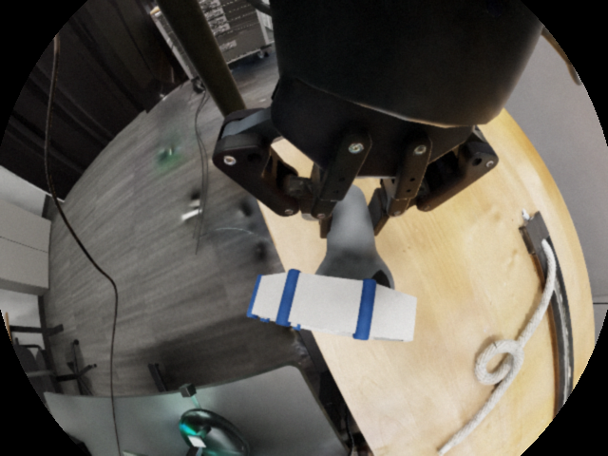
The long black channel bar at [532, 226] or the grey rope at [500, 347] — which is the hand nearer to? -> grey rope
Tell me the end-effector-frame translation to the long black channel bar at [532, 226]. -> 337 mm to the right, 20 mm up, 54 mm forward
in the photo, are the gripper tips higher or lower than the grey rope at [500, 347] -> higher
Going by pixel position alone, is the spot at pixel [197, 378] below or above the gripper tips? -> below
